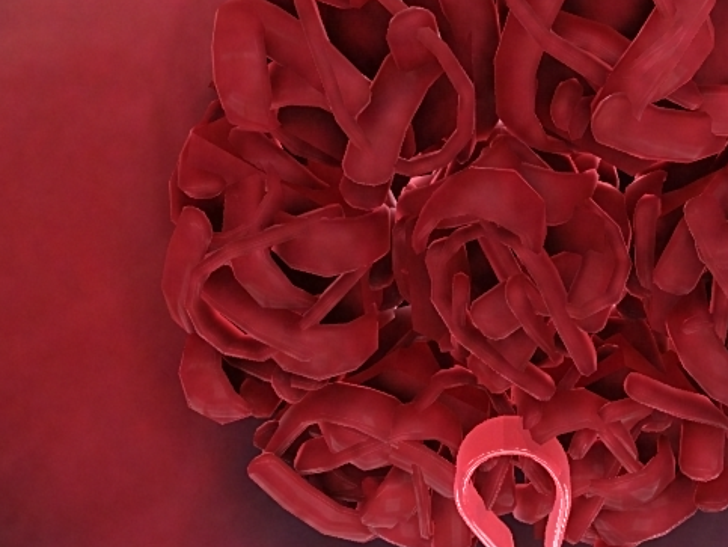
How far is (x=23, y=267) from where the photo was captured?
0.483 feet

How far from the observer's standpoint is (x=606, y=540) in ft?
0.53

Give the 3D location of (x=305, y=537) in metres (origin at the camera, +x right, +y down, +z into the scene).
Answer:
(-0.013, 0.060, 0.190)

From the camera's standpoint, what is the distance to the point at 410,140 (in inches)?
5.69

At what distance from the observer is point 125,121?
177mm

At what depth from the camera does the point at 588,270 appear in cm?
14.6

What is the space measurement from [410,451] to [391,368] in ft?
0.06

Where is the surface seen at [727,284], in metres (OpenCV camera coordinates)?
(0.062, 0.001, 0.134)

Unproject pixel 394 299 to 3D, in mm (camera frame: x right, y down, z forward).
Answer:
(7, 5, 173)

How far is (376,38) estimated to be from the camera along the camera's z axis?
14.6 cm

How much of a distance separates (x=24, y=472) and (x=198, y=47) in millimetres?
96

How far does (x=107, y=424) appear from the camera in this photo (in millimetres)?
162

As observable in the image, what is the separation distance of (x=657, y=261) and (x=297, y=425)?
0.252ft

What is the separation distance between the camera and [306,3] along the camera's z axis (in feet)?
0.46

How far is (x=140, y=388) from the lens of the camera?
177 millimetres
